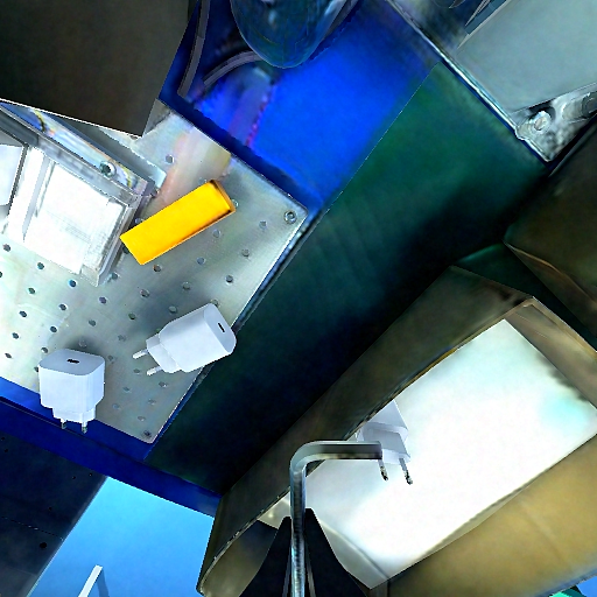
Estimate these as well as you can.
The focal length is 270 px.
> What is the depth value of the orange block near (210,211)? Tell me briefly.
About 18.3 centimeters.
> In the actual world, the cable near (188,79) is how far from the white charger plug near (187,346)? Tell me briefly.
~17.7 centimeters
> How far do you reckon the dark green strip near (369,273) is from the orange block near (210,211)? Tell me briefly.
About 12.9 centimeters.
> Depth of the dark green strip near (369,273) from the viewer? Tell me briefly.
Roughly 22.3 centimeters.
